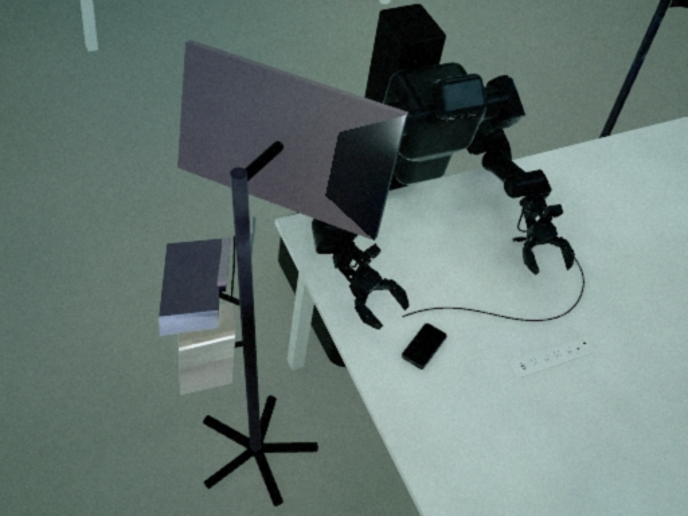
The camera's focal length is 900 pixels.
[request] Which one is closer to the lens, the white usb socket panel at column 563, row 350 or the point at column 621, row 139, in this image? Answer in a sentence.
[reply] The white usb socket panel at column 563, row 350 is the nearer one.
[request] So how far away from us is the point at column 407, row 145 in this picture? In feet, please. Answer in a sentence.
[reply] I'd say 8.9 feet.
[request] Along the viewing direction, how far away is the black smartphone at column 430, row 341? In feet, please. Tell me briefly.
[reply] 8.8 feet, roughly.
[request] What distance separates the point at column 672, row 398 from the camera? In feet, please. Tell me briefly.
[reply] 8.7 feet.
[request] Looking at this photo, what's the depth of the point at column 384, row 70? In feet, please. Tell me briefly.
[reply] 9.3 feet, roughly.
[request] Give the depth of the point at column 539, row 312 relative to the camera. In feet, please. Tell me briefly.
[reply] Close to 9.2 feet.
